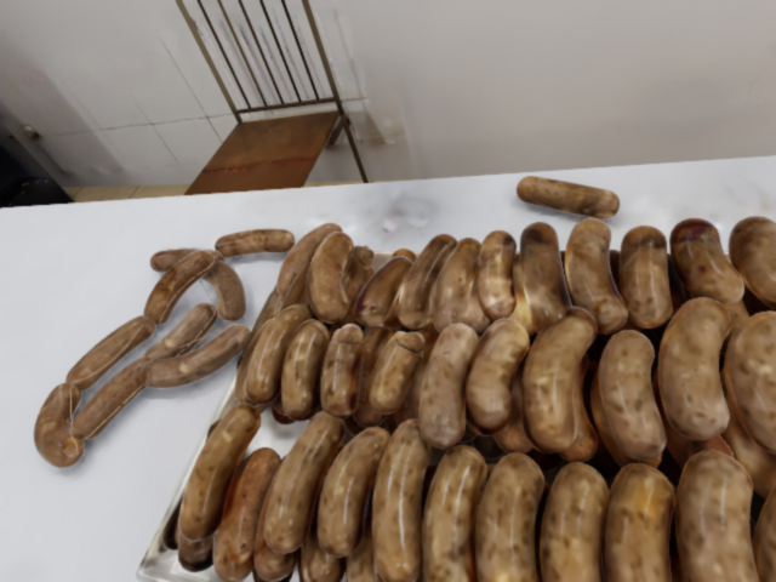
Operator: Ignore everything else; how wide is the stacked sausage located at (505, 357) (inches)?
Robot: about 1.3 inches
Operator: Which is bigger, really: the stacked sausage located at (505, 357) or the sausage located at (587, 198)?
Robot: the sausage
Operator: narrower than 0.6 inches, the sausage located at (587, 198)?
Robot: no
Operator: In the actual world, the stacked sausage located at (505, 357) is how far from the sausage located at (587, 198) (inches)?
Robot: about 10.2 inches
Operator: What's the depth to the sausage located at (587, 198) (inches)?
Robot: about 19.1 inches
